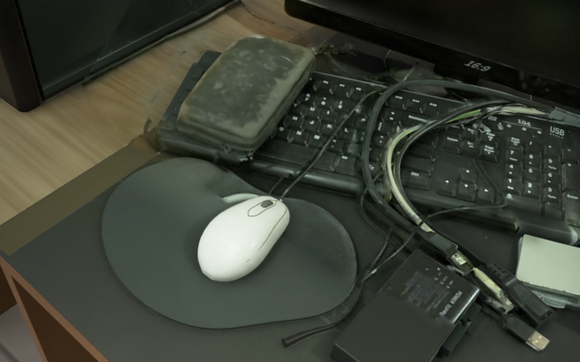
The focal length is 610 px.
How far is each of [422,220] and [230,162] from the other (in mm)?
198

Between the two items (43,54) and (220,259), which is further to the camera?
(43,54)

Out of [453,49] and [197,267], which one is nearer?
[197,267]

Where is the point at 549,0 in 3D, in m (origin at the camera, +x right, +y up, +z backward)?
(0.254, 0.177, -0.595)

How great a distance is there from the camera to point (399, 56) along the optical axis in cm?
75.5

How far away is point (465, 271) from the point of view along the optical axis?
0.52m

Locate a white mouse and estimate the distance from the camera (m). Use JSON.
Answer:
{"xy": [249, 235], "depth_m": 0.511}

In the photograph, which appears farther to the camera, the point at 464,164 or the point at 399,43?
the point at 399,43

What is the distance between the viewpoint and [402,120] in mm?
651

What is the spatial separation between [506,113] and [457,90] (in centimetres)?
7.5

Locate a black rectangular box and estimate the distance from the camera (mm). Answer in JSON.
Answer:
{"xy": [409, 325], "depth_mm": 478}

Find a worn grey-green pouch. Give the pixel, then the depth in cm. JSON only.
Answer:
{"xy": [220, 110], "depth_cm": 60.4}

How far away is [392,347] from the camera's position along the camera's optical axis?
1.521 ft

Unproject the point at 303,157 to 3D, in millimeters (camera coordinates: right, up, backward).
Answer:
(14, 23, -608)

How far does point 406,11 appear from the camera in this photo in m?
0.66

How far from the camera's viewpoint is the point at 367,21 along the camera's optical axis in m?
0.69

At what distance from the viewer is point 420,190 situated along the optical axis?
593 millimetres

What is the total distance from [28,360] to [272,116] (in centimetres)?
93.0

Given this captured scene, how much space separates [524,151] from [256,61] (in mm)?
295

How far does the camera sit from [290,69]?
63.1 cm
